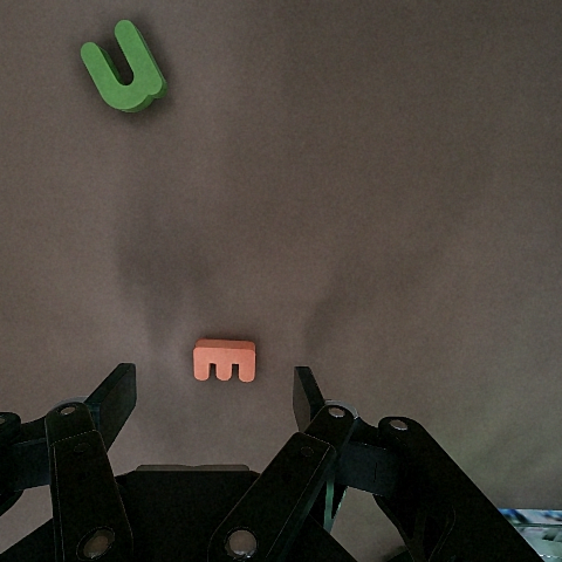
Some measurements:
To center pixel (163, 364) on the gripper's axis, what sideways and vertical motion is required? Reply in plain English.
The sideways and vertical offset from the gripper's axis to pixel (163, 364) is 3.1 cm to the left and 0.1 cm up.
How do I reposition the tool tip sideways and up or down so it's aimed at pixel (157, 317)? Reply in plain English.
The horizontal and vertical correction to target pixel (157, 317) is 3.1 cm to the left and 2.9 cm up.
left or right to line up w/ pixel (376, 349)? Reply in plain English.
Horizontally, pixel (376, 349) is offset from the gripper to the right.
What is the up/down distance the TCP must travel in the tool frame to align with pixel (376, 349)? Reply in plain English.
The gripper's vertical error to pixel (376, 349), expressed in its own frame, is 1.0 cm up.
